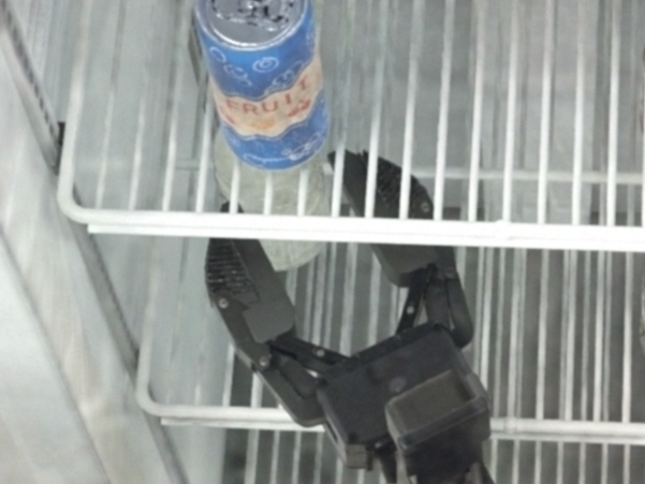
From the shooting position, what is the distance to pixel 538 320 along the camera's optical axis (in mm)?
2036

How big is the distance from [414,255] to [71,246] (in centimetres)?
18.7

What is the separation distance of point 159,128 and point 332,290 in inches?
17.14

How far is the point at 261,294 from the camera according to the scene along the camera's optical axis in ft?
4.59

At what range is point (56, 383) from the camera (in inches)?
53.54

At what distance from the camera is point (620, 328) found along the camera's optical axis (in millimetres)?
2028

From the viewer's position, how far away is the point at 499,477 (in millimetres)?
1985

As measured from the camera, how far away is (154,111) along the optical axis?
1619 millimetres

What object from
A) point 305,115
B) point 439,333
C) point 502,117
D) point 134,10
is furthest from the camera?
point 502,117

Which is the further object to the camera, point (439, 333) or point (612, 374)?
point (612, 374)

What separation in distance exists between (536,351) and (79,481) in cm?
61.2

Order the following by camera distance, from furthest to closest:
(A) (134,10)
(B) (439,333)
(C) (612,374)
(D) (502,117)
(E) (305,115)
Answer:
(C) (612,374) > (D) (502,117) > (A) (134,10) > (B) (439,333) > (E) (305,115)

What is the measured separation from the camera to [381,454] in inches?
54.05

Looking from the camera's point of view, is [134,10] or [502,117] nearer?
[134,10]

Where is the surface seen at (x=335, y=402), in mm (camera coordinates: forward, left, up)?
(1365, -7, -85)

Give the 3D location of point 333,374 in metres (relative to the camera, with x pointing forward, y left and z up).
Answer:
(1.370, -0.006, -0.070)

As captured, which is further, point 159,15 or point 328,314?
point 328,314

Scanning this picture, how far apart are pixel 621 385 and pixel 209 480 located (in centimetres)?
33.3

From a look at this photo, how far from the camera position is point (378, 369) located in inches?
53.96

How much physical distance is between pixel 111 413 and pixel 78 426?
3.29 inches

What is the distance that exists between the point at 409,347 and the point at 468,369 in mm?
34

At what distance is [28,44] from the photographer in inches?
48.68

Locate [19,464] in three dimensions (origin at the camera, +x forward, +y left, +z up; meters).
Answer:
(2.188, 0.256, -0.188)
